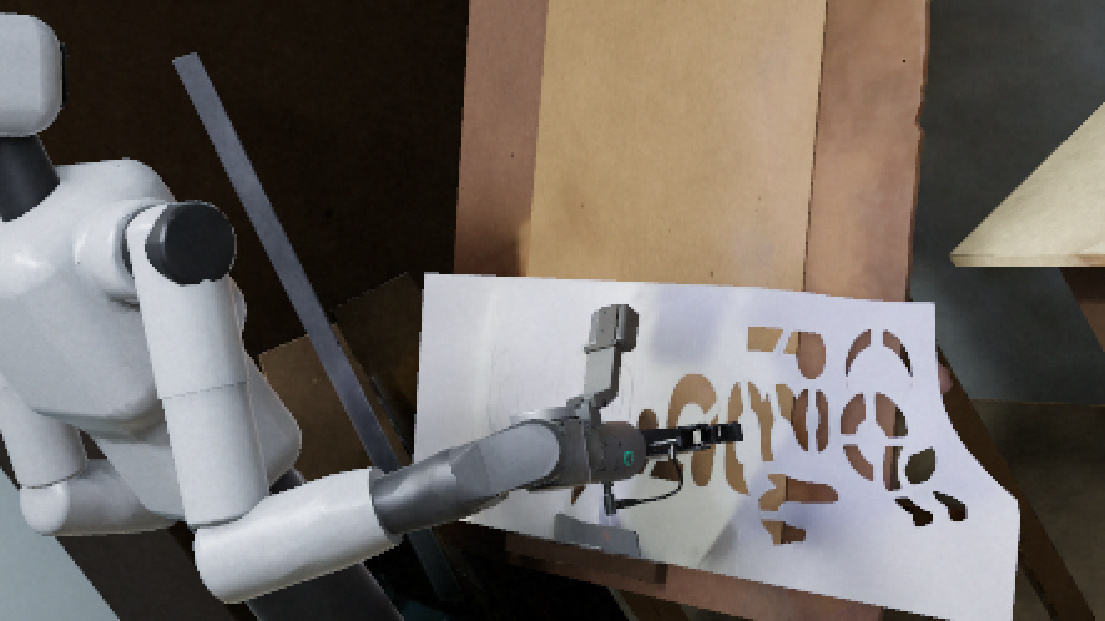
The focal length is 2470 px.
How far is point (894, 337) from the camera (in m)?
2.434
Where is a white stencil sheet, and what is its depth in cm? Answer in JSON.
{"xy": [467, 395], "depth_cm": 311.1}
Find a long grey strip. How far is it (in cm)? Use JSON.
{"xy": [205, 93], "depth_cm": 317.0}
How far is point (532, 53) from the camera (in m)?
2.994
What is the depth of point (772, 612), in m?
2.593
